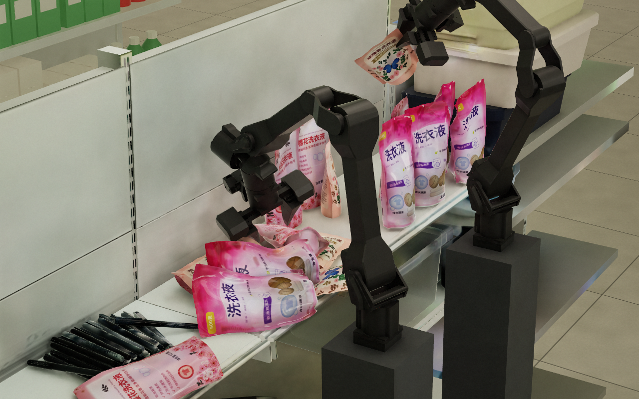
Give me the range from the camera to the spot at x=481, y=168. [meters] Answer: 2.45 meters
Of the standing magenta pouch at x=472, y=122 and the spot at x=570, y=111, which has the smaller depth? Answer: the standing magenta pouch at x=472, y=122
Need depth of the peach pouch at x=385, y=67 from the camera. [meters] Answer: 2.61 meters
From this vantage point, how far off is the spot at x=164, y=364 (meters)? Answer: 2.02 meters
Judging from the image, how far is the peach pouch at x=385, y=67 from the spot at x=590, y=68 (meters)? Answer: 1.18 meters
